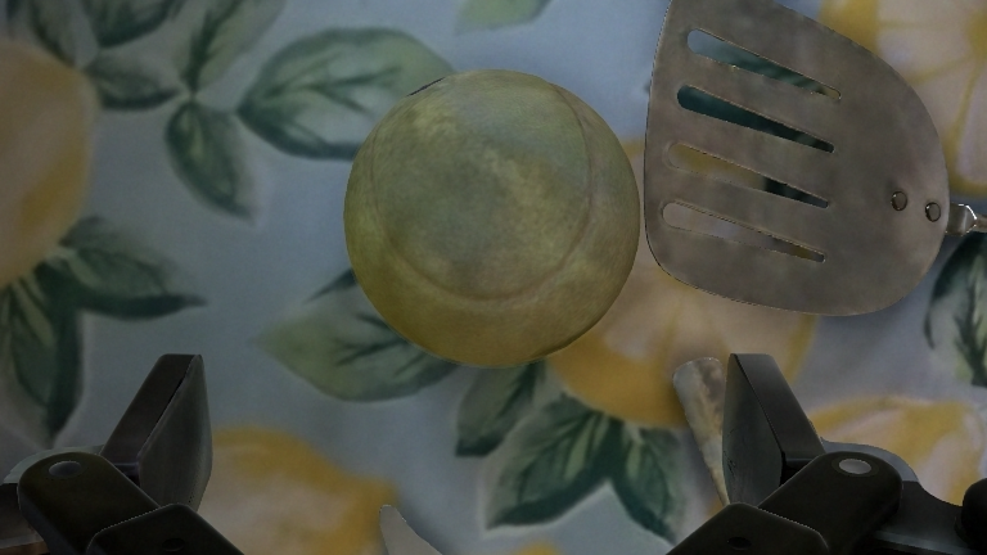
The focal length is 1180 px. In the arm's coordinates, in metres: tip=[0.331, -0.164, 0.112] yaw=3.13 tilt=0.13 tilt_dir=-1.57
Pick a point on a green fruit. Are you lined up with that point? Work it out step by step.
Green fruit: at (458, 184)
Where the gripper would land: (473, 326)
Gap right in the image ≈ -0.003 m
Gap up in the image ≈ 0.030 m
Image right, in the arm's axes = (cos(yaw), sin(yaw)) = (cos(3.13), sin(3.13)) = (-1.000, 0.012)
Image up, in the arm's axes = (-sin(yaw), cos(yaw)) = (-0.012, -1.000)
Move = gap right * image right + gap up * image up = -0.003 * (-1.000, 0.012) + 0.030 * (-0.012, -1.000) = (0.003, -0.030) m
Goal = tip + move = (0.331, -0.164) + (0.003, -0.030) = (0.334, -0.194) m
Length of the move = sqrt(0.003^2 + (-0.030)^2) = 0.030 m
Lined up (within 0.02 m)? 0.030 >= 0.02, so no
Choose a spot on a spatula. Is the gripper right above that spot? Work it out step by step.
Spatula: at (884, 117)
Where the gripper would land: (473, 326)
Gap right in the image ≈ 0.099 m
Gap up in the image ≈ 0.038 m
Image right, in the arm's axes = (cos(yaw), sin(yaw)) = (cos(3.13), sin(3.13)) = (-1.000, 0.012)
Image up, in the arm's axes = (-sin(yaw), cos(yaw)) = (-0.012, -1.000)
Move = gap right * image right + gap up * image up = 0.099 * (-1.000, 0.012) + 0.038 * (-0.012, -1.000) = (-0.099, -0.037) m
Goal = tip + move = (0.331, -0.164) + (-0.099, -0.037) = (0.232, -0.201) m
Length of the move = sqrt((-0.099)^2 + (-0.037)^2) = 0.106 m
Lined up (within 0.02 m)? 0.106 >= 0.02, so no
